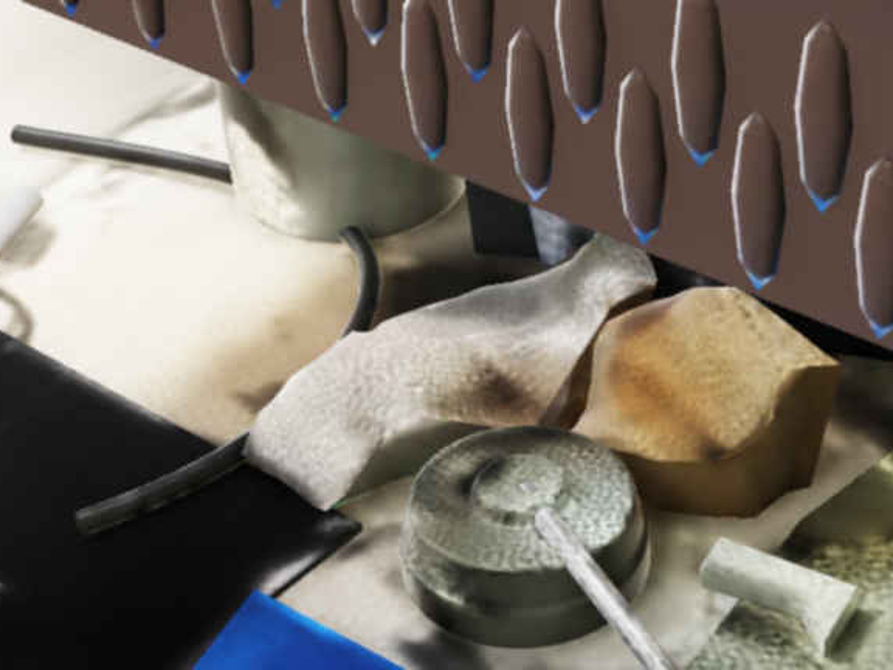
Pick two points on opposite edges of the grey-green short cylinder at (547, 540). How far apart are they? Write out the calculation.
Actual size ≈ 7.8 cm
Endpoints: (403, 519), (649, 555)
Size in pixels = sqrt((649 - 403)^2 + (555 - 519)^2) = 249 px
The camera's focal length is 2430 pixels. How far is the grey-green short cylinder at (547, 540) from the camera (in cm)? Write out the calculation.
Depth = focal length * actual size / size in pixels = 2430 * 7.8 / 249 = 76.1 cm
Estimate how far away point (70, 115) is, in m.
1.012
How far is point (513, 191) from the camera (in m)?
0.404
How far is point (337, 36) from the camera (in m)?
0.410
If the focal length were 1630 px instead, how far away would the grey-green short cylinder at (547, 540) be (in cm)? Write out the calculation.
Depth = focal length * actual size / size in pixels = 1630 * 7.8 / 249 = 51.1 cm
